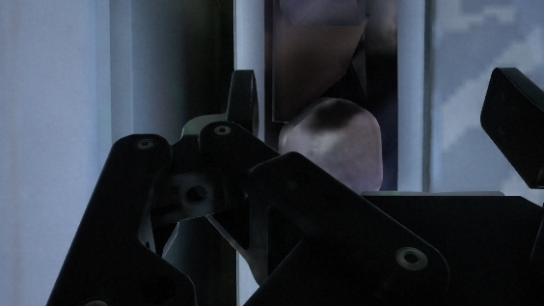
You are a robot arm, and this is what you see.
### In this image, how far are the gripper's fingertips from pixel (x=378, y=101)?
about 0.045 meters

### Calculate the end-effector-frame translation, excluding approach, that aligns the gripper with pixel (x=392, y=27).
right: 0.022 meters; up: 0.004 meters

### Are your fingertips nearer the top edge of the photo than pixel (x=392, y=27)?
no

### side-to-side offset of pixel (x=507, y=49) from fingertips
right: 0.075 meters

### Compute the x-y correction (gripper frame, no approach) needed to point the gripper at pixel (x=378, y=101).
right: 0.017 meters; down: 0.025 meters

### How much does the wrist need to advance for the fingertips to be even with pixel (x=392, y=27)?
about 0.048 meters

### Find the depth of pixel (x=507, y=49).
about 0.217 meters

